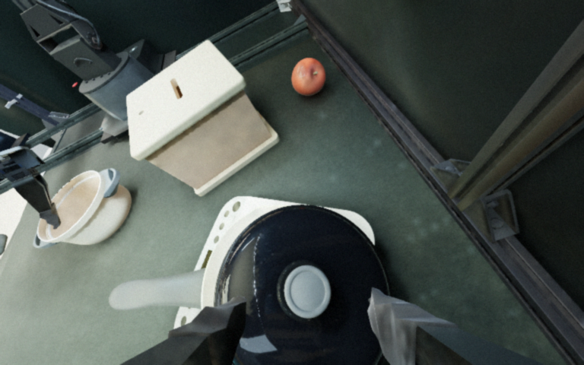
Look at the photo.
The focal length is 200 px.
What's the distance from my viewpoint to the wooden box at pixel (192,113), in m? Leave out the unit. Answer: 0.214
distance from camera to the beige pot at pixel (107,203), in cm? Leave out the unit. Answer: 30.3
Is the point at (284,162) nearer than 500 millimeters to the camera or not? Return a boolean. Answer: true
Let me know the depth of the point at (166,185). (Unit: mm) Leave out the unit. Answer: 338
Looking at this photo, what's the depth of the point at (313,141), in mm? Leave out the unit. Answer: 284
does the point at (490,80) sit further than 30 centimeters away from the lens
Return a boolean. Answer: false
